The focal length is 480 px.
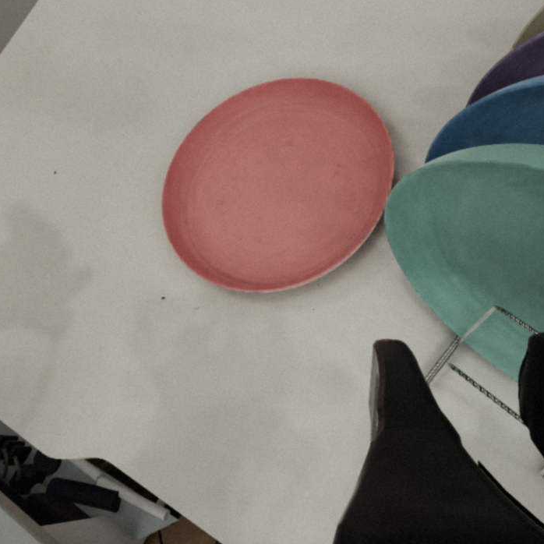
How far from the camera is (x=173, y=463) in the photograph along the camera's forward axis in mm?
366

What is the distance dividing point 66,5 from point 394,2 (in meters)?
0.431

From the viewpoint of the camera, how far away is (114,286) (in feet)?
1.455

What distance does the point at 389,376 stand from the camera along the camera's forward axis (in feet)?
0.297

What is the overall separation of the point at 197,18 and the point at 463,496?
1.913ft

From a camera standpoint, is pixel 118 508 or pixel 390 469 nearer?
pixel 390 469

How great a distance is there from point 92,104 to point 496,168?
1.546ft

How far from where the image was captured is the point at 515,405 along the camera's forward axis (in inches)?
12.08

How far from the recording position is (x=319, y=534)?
12.50 inches

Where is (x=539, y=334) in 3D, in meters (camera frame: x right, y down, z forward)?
(0.061, 0.014, 0.109)

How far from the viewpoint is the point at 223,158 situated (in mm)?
451

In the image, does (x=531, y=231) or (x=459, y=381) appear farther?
(x=459, y=381)

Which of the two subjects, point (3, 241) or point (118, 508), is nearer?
point (3, 241)

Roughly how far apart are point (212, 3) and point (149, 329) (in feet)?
1.223

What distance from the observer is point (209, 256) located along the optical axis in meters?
0.414

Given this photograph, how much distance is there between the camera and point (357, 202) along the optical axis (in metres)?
0.390

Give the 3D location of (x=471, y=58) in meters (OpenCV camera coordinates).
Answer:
(0.170, -0.182, 0.407)
